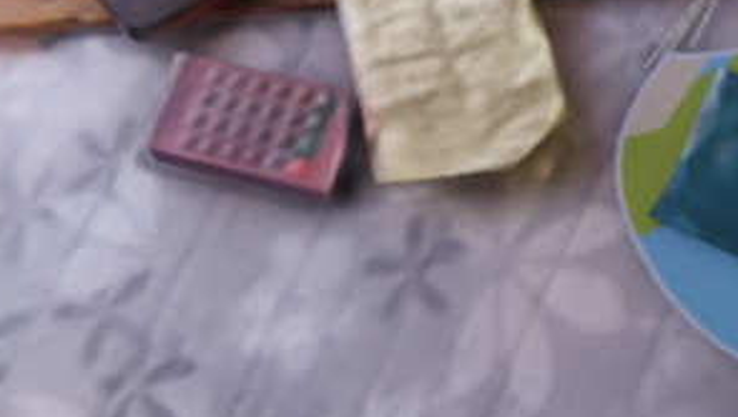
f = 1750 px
the surface at (528, 61) camera range (centimetres) = 70.3
dist the red calculator at pixel (244, 136) to the yellow paper note at pixel (427, 61) (centimetres) = 8.1
Distance (the surface at (94, 3), the surface at (420, 41)) (centimetres) = 15.3
depth reading for the yellow paper note at pixel (427, 61) (centimetres) = 71.3
